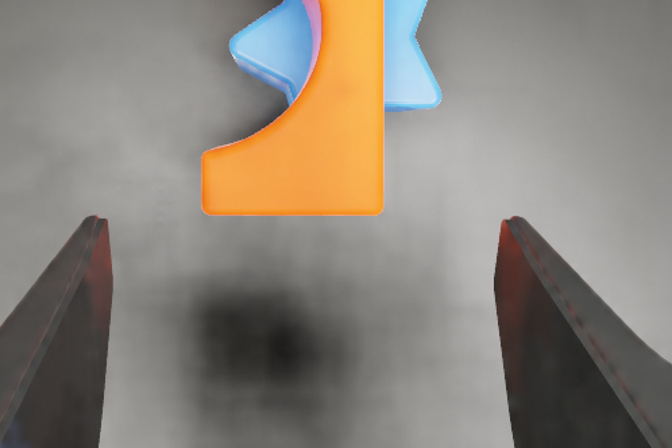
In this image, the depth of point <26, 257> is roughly 0.192 metres.
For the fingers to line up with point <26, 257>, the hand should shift 0.065 metres left.
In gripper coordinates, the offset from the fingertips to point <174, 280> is 0.028 metres left, 0.051 metres down and 0.068 metres forward.
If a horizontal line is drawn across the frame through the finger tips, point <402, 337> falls below it.
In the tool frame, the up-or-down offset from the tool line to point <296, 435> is 0.086 metres down.
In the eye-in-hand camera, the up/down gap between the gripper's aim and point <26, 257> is 0.046 metres down.
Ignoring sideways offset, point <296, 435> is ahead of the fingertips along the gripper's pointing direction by 0.053 metres.
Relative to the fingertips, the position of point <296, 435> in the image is lower.
